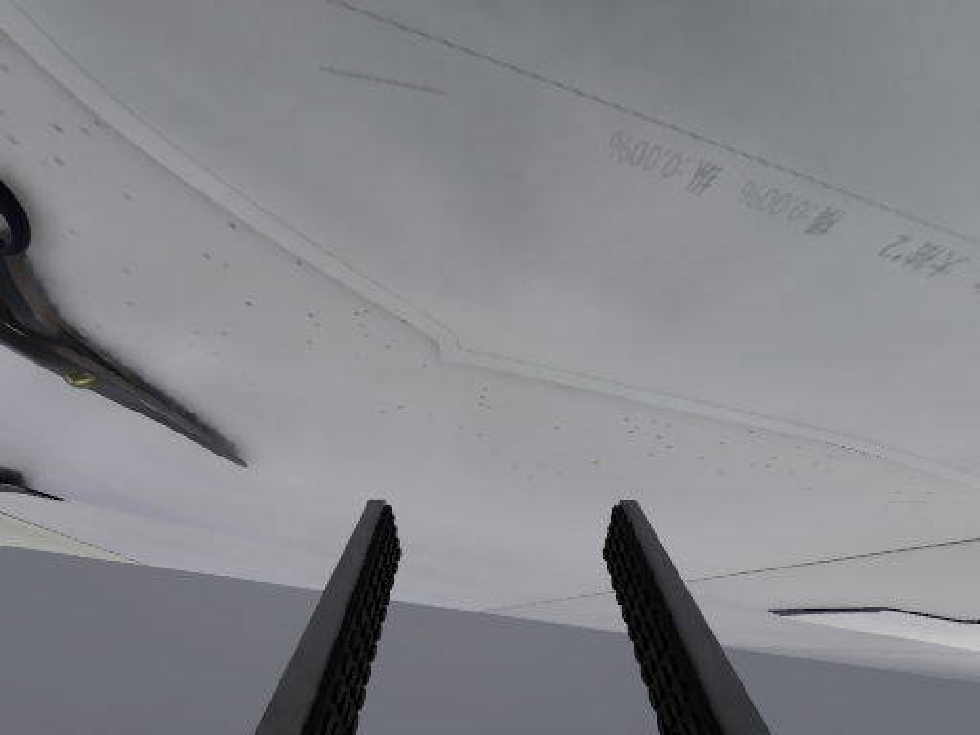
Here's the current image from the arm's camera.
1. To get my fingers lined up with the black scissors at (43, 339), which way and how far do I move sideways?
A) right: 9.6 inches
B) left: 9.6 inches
B
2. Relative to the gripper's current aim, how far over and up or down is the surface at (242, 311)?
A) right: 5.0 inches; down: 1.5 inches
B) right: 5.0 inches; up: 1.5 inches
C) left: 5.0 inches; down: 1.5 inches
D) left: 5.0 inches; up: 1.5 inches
D
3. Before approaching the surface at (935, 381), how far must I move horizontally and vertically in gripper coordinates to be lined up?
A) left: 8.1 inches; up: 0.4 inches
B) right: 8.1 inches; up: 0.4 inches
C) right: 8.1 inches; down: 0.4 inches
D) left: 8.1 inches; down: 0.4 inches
B
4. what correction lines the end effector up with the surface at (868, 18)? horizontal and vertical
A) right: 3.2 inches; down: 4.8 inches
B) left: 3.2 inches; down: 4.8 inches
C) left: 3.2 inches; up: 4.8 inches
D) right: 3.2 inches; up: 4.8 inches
D
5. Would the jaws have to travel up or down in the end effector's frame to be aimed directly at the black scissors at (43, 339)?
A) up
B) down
A
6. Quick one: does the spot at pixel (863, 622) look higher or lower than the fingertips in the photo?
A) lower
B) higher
A
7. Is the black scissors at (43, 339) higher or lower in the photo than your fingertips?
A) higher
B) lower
A
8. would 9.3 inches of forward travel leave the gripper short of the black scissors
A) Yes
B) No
B
